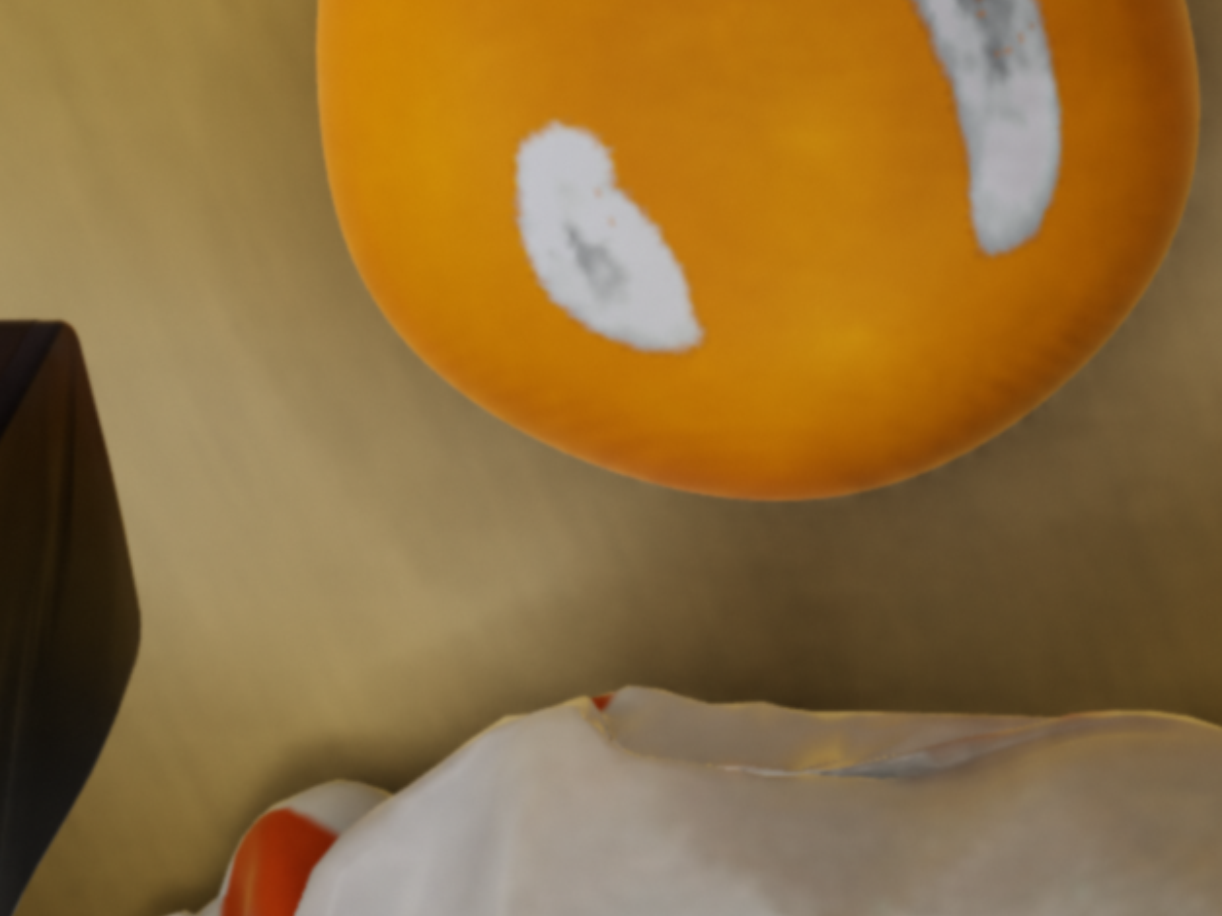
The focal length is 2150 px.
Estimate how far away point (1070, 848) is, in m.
0.174
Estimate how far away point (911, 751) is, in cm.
20.0
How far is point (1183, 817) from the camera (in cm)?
17.6
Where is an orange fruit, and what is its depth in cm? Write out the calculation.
Pixel: (786, 78)
Opposite edges: (316, 53), (1194, 53)
Span in the image = 1194 - 316 = 878 px
Physical span ≈ 7.0 cm
Depth = focal length * physical span / span in the image = 2150 * 7.0 / 878 = 17.1 cm
